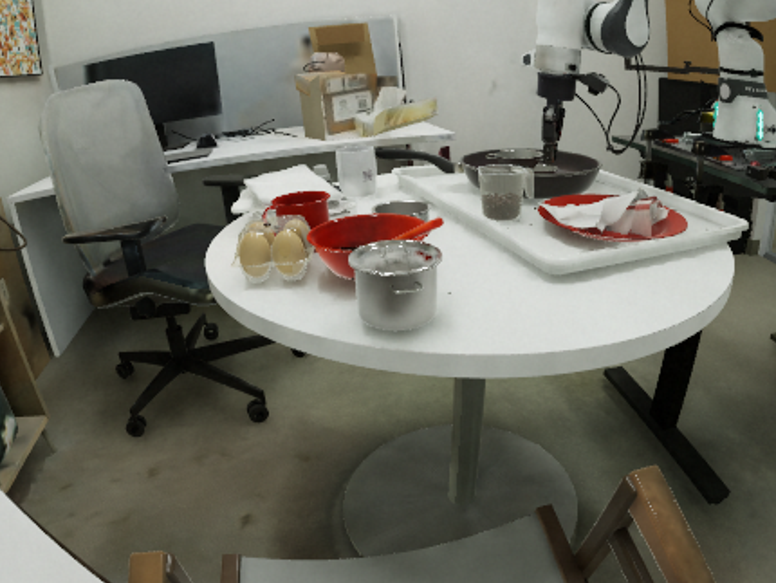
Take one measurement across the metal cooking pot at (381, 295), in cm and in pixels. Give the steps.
True size ≈ 8.3 cm
Opposite edges: (357, 300), (436, 294)
Size in pixels = √((436 − 357)² + (300 − 294)²) = 79 px
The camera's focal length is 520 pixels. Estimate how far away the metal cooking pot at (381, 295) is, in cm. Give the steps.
Depth = focal length × true size ÷ size in pixels = 520 × 8.3 ÷ 79 = 54.6 cm
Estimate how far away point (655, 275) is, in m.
0.588
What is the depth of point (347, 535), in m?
1.130
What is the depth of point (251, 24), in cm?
234.2
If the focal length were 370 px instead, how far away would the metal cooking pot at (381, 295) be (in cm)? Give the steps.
Depth = focal length × true size ÷ size in pixels = 370 × 8.3 ÷ 79 = 38.9 cm
